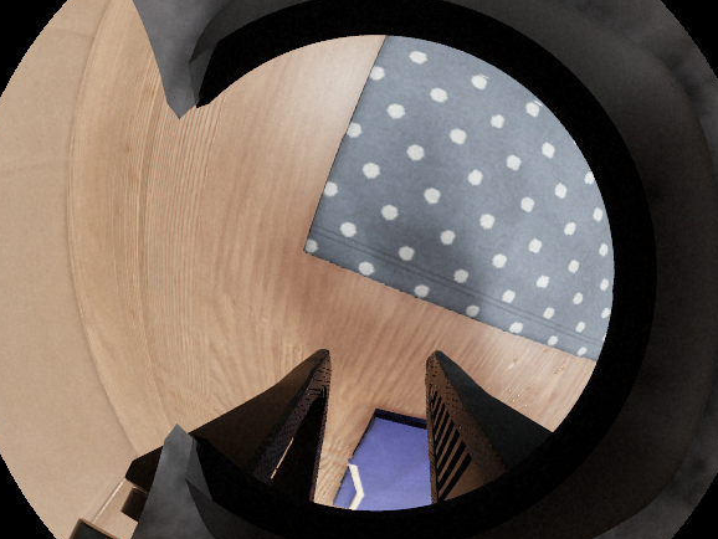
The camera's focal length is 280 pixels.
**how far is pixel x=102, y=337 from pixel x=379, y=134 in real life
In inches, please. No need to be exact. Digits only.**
16

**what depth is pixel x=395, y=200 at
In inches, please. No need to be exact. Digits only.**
6

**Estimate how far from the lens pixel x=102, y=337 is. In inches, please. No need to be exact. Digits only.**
10

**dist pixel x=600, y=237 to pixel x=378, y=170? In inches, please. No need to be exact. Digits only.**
6

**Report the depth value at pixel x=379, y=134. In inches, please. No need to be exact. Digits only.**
5

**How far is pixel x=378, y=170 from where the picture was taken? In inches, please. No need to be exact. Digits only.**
6

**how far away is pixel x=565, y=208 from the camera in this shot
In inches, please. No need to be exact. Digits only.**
5

